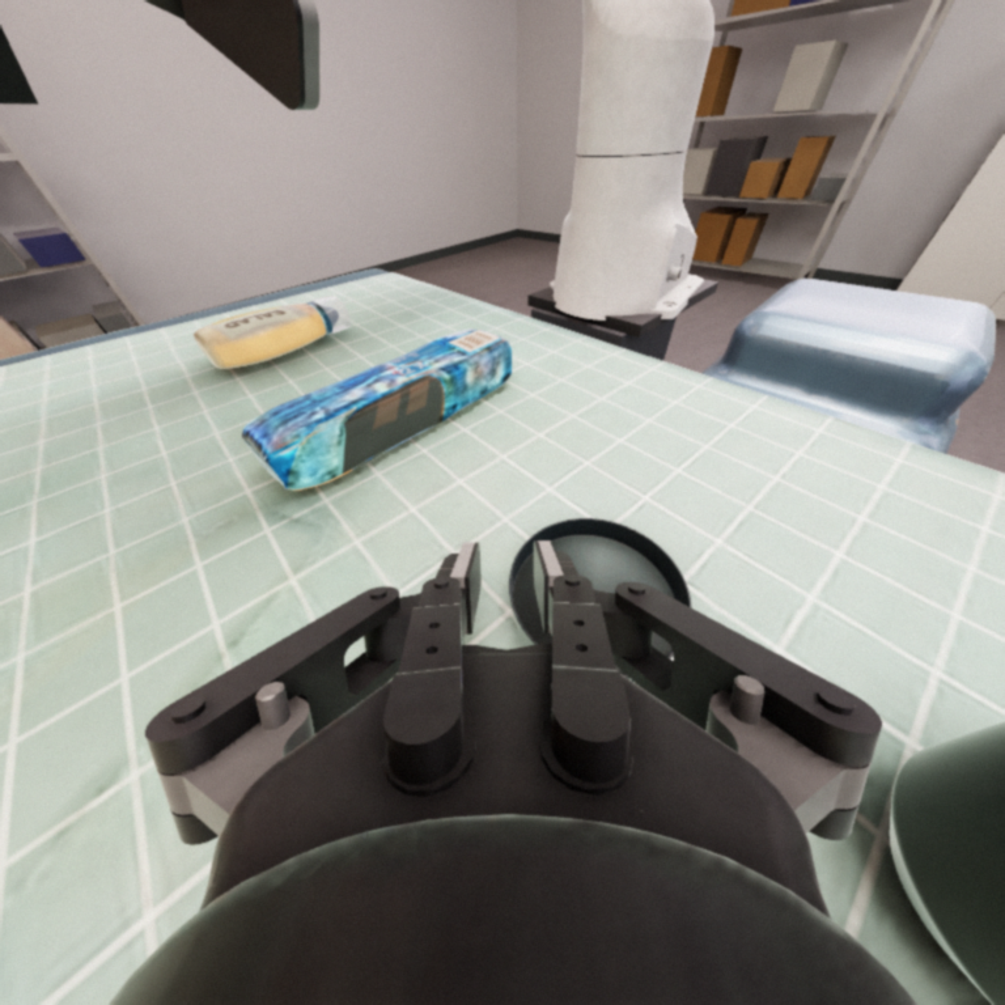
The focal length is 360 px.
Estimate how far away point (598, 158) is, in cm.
34.5
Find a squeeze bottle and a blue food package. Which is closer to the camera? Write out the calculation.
Squeeze bottle: pixel (227, 343), depth ~ 35.2 cm
Blue food package: pixel (399, 387), depth ~ 25.3 cm
Comparison: 25.3 < 35.2
Answer: blue food package
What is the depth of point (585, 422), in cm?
28.9
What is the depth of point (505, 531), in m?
0.213
